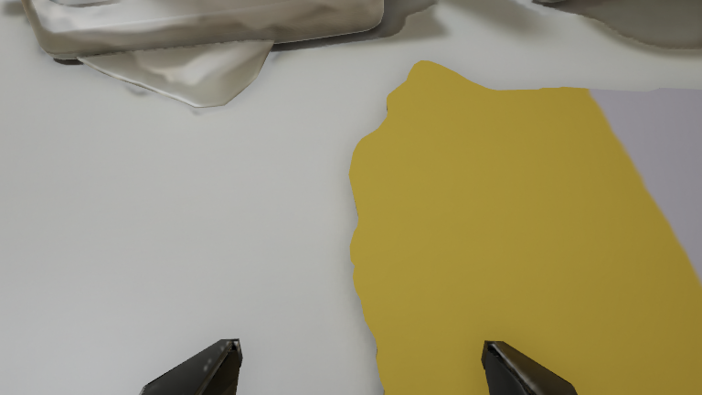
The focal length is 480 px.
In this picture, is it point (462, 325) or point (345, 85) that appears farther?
point (345, 85)

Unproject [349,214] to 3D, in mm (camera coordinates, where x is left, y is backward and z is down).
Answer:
(0, -156, 6)

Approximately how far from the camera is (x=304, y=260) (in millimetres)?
147

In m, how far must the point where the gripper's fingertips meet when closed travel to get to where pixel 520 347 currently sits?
0.057

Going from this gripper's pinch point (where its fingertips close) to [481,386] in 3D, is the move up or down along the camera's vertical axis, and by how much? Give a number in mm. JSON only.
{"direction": "down", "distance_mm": 18}

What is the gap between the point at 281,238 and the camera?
0.495 feet

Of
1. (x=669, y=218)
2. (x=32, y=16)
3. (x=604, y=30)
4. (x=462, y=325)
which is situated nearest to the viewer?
(x=462, y=325)

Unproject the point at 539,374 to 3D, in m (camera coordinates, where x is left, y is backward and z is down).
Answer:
(-0.029, -0.074, 0.027)

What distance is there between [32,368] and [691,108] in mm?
231

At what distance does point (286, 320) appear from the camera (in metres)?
0.136

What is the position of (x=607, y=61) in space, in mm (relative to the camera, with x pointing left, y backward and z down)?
(-107, -200, -57)

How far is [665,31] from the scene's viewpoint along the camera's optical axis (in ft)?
0.696

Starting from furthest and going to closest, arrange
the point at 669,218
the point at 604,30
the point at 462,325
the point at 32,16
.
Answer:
1. the point at 604,30
2. the point at 32,16
3. the point at 669,218
4. the point at 462,325

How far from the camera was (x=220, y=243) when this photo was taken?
14.9 cm

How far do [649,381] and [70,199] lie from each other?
7.02 inches

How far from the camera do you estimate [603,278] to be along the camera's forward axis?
13.8cm

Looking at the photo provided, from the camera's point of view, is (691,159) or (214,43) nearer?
(691,159)

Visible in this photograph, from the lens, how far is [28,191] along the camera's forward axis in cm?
15.9

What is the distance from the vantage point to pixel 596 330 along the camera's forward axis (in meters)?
0.130

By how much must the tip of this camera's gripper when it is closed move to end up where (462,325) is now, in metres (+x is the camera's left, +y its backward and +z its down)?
(-0.028, -0.039, 0.005)

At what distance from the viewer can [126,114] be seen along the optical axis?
0.179 meters

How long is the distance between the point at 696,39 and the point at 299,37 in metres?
0.173

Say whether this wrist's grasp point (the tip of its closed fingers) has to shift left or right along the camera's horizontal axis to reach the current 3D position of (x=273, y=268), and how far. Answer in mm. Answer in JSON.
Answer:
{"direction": "left", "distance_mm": 25}

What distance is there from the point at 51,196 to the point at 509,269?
0.148 meters

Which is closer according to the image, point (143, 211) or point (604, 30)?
point (143, 211)

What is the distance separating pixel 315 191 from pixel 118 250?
2.52 inches

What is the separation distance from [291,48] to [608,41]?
0.450 feet
